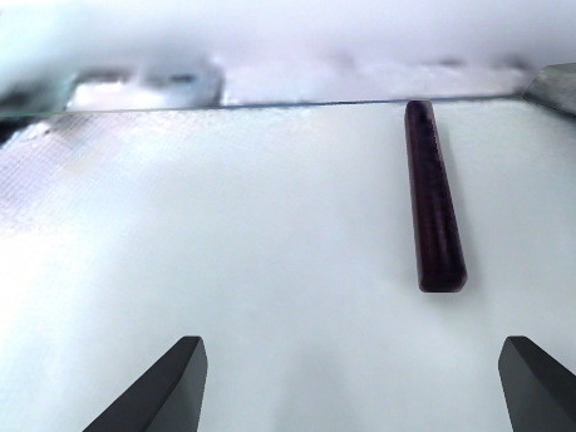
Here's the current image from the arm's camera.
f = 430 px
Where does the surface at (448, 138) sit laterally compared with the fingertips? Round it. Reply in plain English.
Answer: It comes to 2 inches right.
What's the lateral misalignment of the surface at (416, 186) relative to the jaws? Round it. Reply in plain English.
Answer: 1 inch right.
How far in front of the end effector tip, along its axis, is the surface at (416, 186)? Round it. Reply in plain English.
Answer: The surface at (416, 186) is 3 inches ahead.
